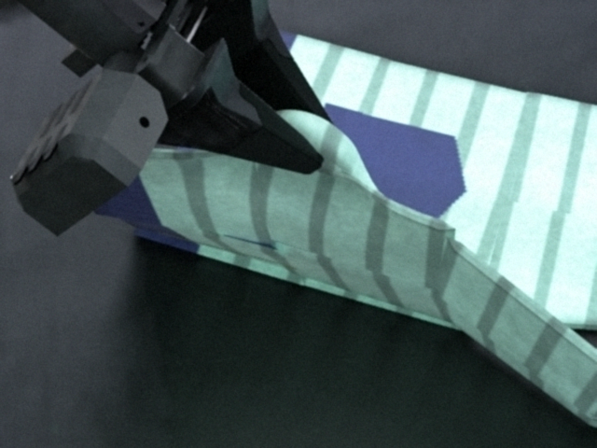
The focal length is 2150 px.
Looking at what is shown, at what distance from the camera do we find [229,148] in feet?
2.773

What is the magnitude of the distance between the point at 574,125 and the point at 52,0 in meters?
0.359

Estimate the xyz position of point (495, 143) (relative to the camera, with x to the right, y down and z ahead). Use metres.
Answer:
(0.098, -0.040, 1.066)

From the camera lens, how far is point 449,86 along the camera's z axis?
42.85 inches

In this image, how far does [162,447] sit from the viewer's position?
0.951m

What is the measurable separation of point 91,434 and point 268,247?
0.116 meters

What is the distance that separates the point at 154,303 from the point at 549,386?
19.4cm

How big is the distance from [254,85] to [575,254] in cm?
23.5

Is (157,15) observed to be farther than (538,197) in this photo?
No

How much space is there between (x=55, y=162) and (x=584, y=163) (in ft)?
1.218

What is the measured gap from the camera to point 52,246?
101.8cm

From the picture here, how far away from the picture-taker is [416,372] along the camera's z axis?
0.983 meters

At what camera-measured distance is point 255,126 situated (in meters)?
0.829

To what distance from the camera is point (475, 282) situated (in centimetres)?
87.0

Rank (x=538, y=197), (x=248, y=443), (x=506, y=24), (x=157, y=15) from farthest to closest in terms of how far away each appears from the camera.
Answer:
(x=506, y=24) → (x=538, y=197) → (x=248, y=443) → (x=157, y=15)

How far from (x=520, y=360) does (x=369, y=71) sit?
0.760 ft

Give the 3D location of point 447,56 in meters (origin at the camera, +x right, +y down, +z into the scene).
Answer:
(0.077, -0.086, 1.109)

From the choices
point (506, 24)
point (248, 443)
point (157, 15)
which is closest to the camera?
point (157, 15)

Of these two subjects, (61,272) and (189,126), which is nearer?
(189,126)

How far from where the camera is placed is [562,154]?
1.063m

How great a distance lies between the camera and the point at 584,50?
1.116m

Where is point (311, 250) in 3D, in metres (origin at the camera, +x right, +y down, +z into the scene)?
(0.005, 0.011, 0.927)
